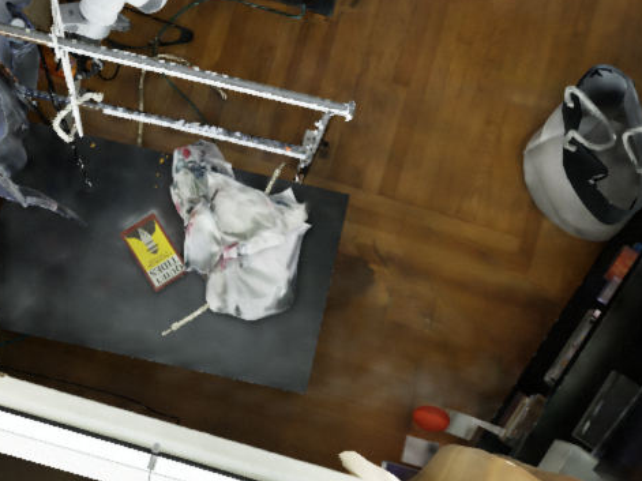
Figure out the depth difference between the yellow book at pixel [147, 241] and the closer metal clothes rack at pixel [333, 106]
About 1.1 m further away.
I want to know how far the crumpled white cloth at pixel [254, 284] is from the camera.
Approximately 3.5 m.
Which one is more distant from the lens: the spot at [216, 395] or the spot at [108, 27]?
I think the spot at [216, 395].
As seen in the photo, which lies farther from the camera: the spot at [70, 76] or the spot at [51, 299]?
The spot at [51, 299].
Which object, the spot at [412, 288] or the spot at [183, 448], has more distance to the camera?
The spot at [412, 288] is further.
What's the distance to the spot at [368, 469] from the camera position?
Estimated at 2.8 m.
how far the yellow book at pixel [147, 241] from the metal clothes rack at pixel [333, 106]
1.3 m
